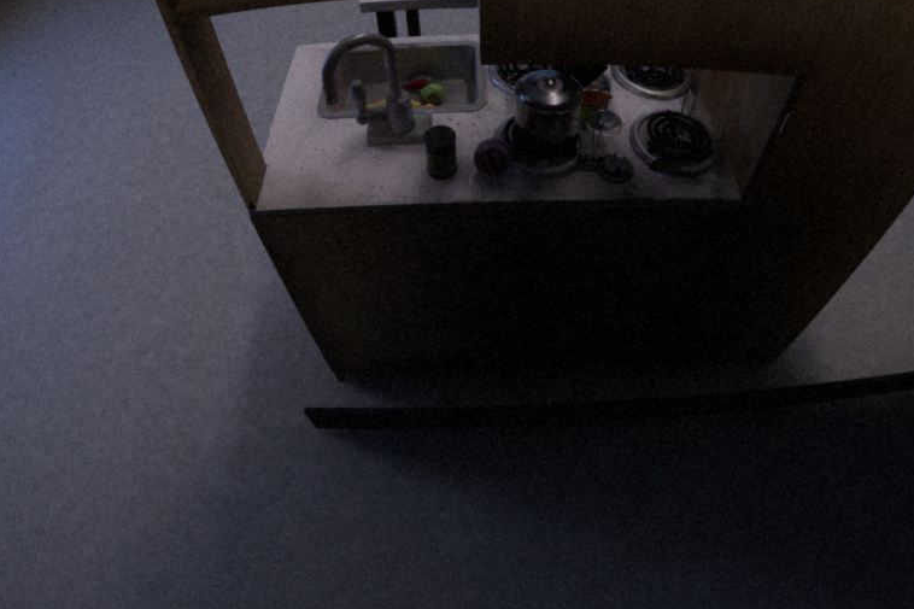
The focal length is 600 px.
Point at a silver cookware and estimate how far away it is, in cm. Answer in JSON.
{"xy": [550, 87], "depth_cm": 75.6}
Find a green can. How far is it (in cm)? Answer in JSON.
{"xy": [446, 150], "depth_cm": 75.4}
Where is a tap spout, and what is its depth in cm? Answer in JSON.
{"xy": [356, 39], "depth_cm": 67.5}
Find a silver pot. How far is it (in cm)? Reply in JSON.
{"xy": [552, 133], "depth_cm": 77.7}
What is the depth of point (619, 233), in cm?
83.4
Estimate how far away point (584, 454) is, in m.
1.190
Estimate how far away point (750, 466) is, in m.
1.157
